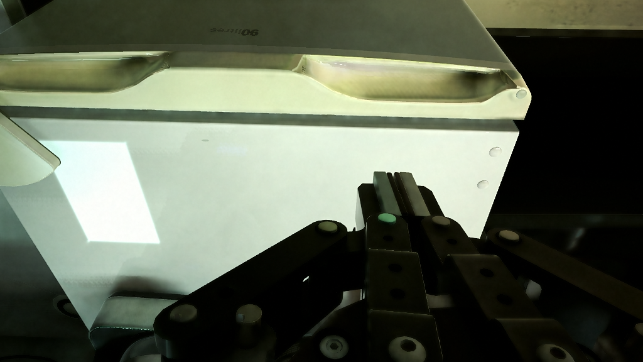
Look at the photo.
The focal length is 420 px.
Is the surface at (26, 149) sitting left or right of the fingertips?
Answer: left
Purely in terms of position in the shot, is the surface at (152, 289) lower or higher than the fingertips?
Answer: lower
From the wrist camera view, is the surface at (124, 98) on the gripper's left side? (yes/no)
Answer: yes
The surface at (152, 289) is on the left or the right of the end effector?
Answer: left
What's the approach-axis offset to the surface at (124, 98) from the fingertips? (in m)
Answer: 0.184m
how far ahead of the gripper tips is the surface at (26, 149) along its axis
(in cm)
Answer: 18.4cm
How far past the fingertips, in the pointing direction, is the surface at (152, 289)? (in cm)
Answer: 25.0cm
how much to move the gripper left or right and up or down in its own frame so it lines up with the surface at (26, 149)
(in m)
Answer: 0.286m left and 0.050m down
